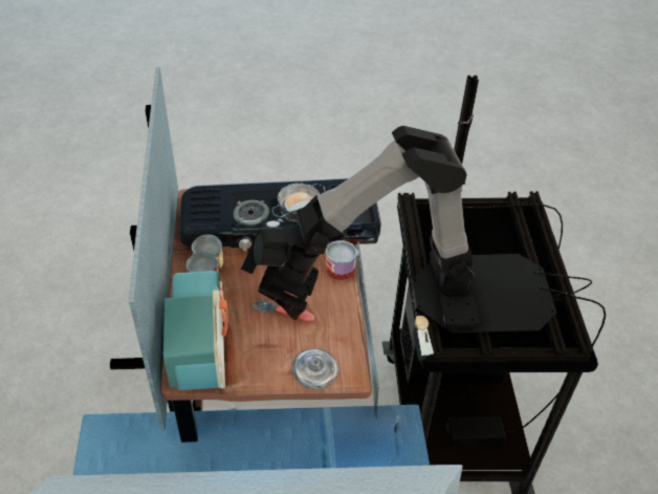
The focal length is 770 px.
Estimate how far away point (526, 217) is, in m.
1.862
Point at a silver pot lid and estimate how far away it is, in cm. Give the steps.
Location: (319, 376)
Edges: (291, 370), (338, 366)
Span in pixels = √((338 − 291)² + (370 − 366)²) = 47 px
Physical span ≈ 9.2 cm
Depth = focal length × physical span ÷ span in pixels = 770 × 9.2 ÷ 47 = 150.7 cm
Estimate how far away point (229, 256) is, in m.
1.734
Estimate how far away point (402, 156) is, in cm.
130.7
